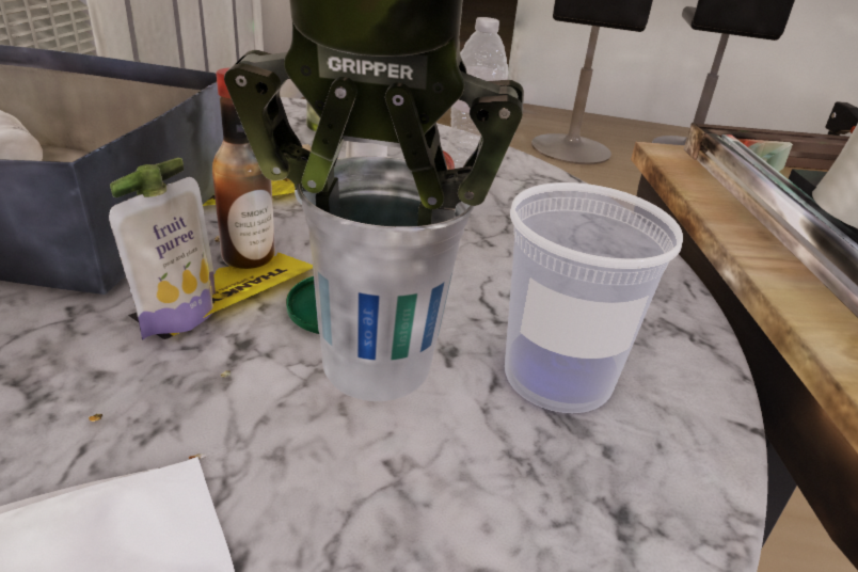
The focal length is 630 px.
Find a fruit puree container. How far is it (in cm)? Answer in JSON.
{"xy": [178, 231], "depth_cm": 47.3}
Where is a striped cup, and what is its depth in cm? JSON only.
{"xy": [391, 317], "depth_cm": 33.4}
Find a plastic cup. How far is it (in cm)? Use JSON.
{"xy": [597, 261], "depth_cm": 37.9}
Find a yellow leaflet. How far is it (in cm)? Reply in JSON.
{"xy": [277, 271], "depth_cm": 57.7}
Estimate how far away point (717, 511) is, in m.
0.399
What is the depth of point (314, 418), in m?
0.433
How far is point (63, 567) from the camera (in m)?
0.320
